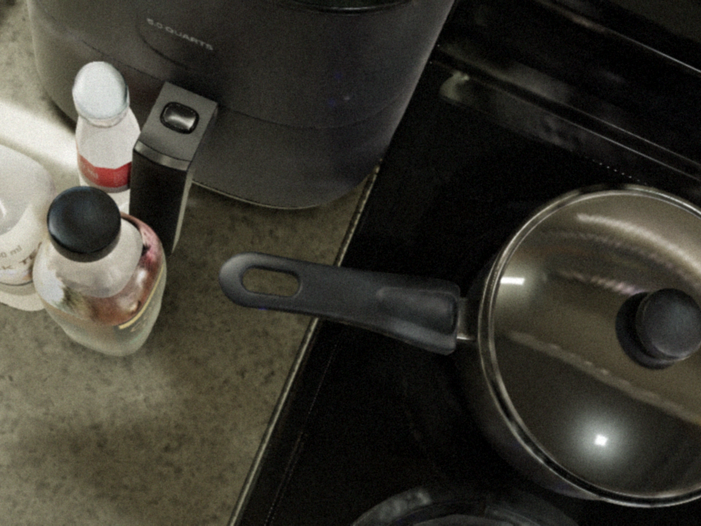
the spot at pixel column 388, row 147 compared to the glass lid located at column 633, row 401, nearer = glass lid located at column 633, row 401
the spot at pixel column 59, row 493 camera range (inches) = 26.2
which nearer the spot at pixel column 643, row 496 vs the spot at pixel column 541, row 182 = spot at pixel column 643, row 496
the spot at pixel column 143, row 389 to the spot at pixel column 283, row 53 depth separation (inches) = 7.0
